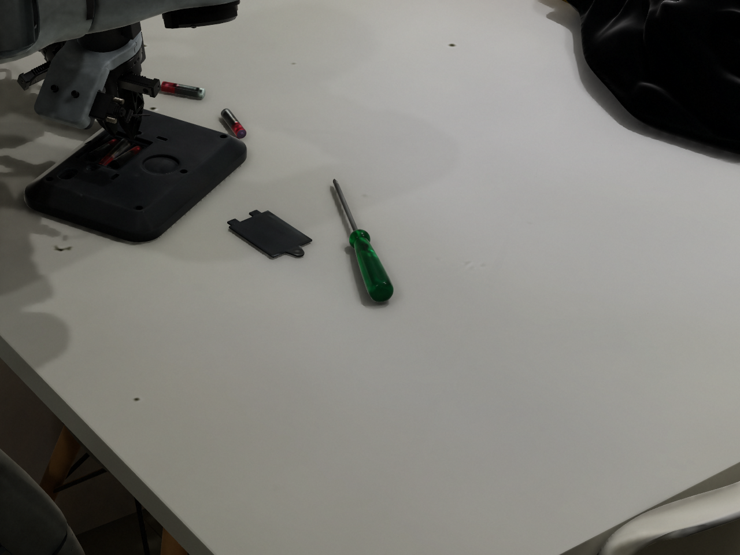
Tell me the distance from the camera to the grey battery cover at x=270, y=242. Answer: about 1.62 meters
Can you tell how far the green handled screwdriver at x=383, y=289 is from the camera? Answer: about 1.55 meters
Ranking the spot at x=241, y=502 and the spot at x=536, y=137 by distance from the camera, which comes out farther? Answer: the spot at x=536, y=137
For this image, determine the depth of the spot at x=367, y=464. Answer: about 1.38 meters
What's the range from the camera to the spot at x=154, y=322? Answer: about 1.51 meters
